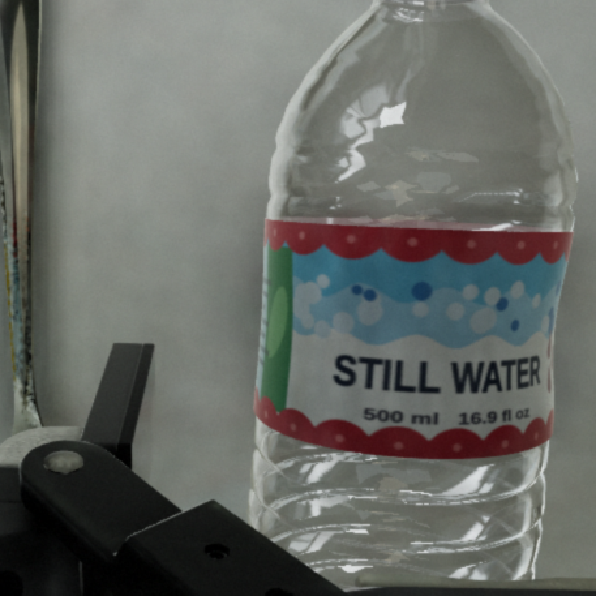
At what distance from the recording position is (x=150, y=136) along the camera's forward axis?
21.8cm

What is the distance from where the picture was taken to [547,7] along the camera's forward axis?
21.7cm

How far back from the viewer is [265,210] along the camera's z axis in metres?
0.222

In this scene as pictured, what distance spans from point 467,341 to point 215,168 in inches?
3.41

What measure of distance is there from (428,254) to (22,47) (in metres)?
0.112

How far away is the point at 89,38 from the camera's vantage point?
0.215m

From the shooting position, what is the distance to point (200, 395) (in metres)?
0.228

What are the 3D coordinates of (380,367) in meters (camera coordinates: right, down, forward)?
(0.015, 0.013, 0.161)

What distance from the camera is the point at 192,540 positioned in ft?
0.286

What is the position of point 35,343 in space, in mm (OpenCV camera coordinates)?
(-68, 12, 224)

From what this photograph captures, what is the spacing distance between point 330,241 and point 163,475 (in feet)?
0.322

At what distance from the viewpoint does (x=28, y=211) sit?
8.24 inches

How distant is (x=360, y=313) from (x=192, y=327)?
75mm

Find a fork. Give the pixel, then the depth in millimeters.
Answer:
[21, 17], 206 millimeters

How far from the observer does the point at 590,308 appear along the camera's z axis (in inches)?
8.97
